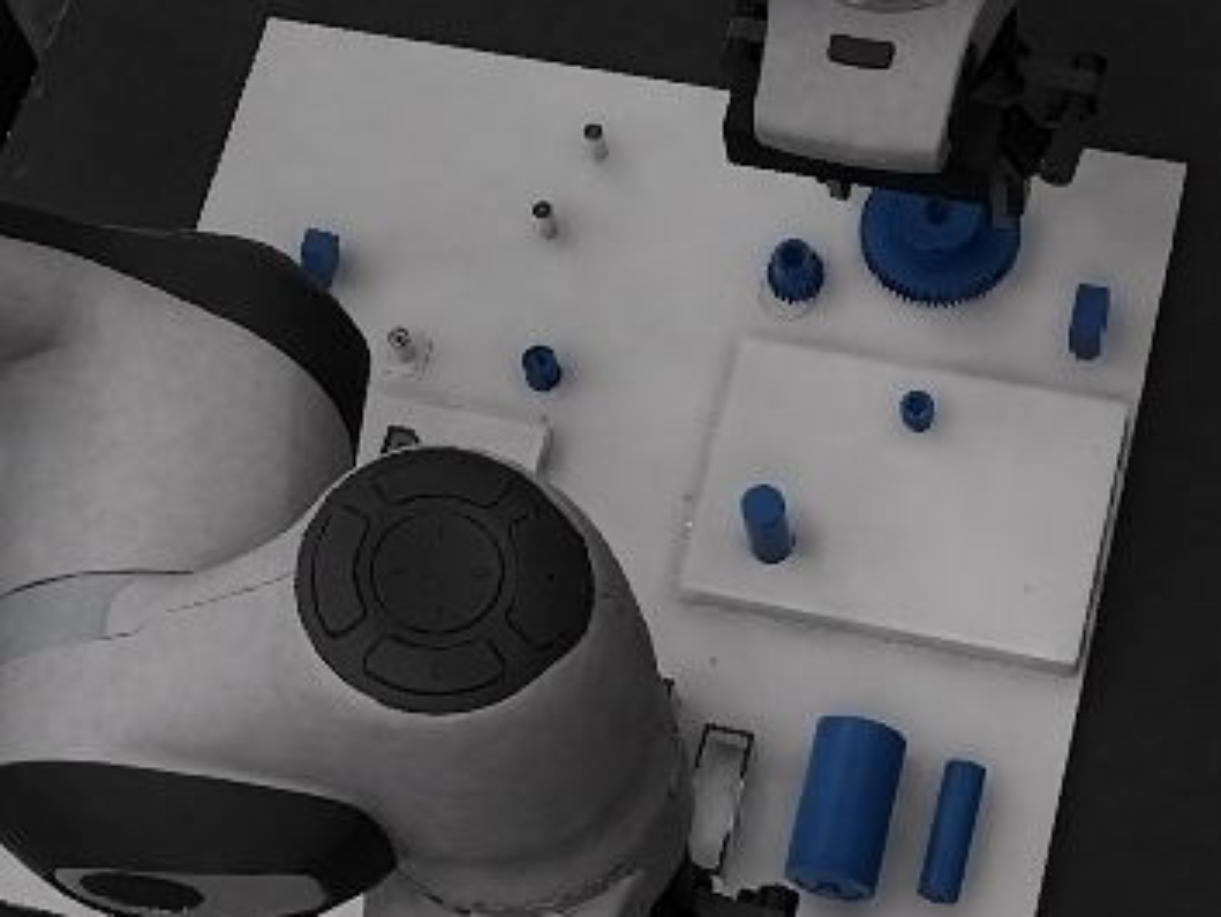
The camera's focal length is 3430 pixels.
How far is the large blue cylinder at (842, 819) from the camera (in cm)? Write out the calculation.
Actual span ~ 6.3 cm
Edge pixels: (826, 895), (865, 720)
Span in pixels = sqrt((865 - 826)**2 + (895 - 720)**2) = 179 px
Depth = focal length * actual span / span in pixels = 3430 * 6.3 / 179 = 120.7 cm
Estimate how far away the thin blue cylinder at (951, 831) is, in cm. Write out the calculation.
Actual span ~ 5.1 cm
Edge pixels: (936, 902), (967, 761)
Span in pixels = sqrt((967 - 936)**2 + (902 - 761)**2) = 144 px
Depth = focal length * actual span / span in pixels = 3430 * 5.1 / 144 = 121.5 cm
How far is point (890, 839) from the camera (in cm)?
122.9
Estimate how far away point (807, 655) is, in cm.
126.7
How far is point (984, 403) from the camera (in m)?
1.290
